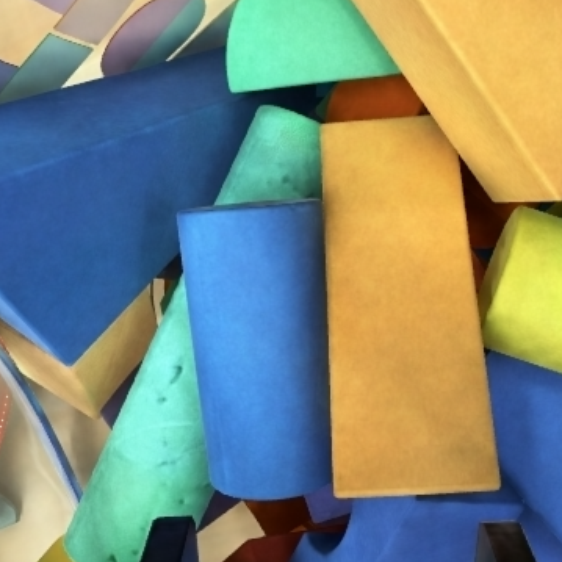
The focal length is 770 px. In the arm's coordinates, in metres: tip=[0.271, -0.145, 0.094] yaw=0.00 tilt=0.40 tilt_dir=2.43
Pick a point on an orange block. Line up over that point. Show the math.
Orange block: at (392, 285)
Spot straight below the gripper: (392, 472)
Error right in the picture: about -0.006 m
Error up in the picture: about 0.040 m
Picture right, in the arm's axes = (cos(yaw), sin(yaw)) = (cos(0.00), sin(0.00)) = (1.000, 0.000)
Picture up, in the arm's axes = (-sin(yaw), cos(yaw)) = (0.000, 1.000)
Move = error right * picture right + error up * picture up = -0.006 * (1.000, 0.000) + 0.040 * (0.000, 1.000) = (-0.006, 0.040) m
New position = tip + move = (0.271, -0.145) + (-0.006, 0.040) = (0.265, -0.105) m
Distance to move = sqrt((-0.006)^2 + 0.040^2) = 0.040 m
Already lined up (within 0.02 m)? 0.040 >= 0.02, so no
